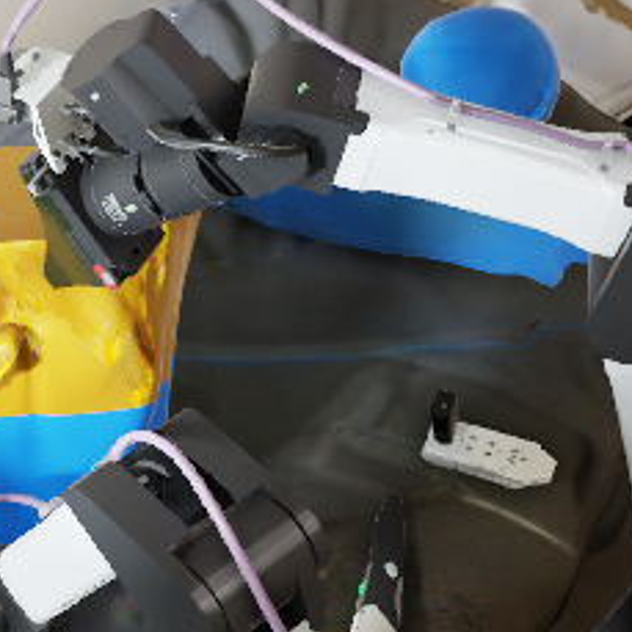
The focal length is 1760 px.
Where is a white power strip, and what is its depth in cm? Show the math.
Location: (492, 465)
Edges: (427, 438), (551, 473)
Size in pixels = sqrt((551 - 427)^2 + (473 - 438)^2) = 129 px
Actual size: about 11.9 cm
Distance = focal length * actual size / size in pixels = 1760 * 11.9 / 129 = 162.4 cm
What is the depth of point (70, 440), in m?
1.34
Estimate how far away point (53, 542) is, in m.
1.07
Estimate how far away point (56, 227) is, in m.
1.17
